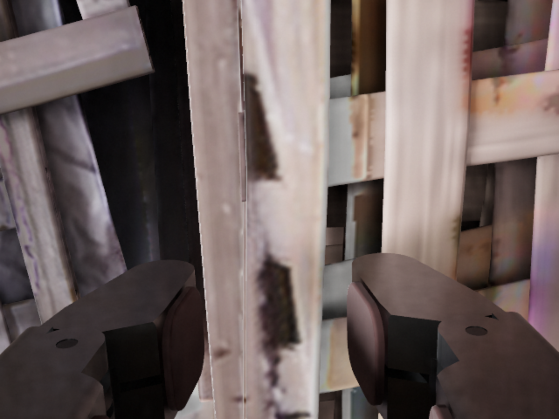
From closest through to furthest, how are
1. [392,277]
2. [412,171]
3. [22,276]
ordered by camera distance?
1. [392,277]
2. [412,171]
3. [22,276]

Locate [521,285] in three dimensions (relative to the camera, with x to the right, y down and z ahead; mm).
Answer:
(102, 32, 268)

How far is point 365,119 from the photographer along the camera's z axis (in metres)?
0.234

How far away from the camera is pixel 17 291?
0.419 meters

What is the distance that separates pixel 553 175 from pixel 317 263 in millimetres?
101

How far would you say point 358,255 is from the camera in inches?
10.55

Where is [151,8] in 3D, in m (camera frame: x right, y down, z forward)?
(-0.100, -0.157, 0.498)

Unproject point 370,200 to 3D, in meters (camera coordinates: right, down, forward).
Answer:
(0.037, -0.004, 0.260)

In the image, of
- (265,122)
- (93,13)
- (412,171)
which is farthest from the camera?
(93,13)

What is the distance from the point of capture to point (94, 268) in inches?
16.63

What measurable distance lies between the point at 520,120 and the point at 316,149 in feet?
0.265

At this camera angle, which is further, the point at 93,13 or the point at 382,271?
the point at 93,13

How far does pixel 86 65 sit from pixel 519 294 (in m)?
0.257

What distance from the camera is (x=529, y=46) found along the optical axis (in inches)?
9.84

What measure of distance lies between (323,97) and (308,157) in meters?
0.022

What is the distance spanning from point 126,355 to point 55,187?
27.0 cm

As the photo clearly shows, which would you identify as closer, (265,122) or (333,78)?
(265,122)

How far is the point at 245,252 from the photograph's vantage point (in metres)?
0.245

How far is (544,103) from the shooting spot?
0.242 metres

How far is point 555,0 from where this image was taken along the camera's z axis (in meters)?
0.232

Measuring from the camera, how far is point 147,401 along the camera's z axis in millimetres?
167

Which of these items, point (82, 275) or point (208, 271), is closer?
point (208, 271)

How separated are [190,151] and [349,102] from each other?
0.958ft
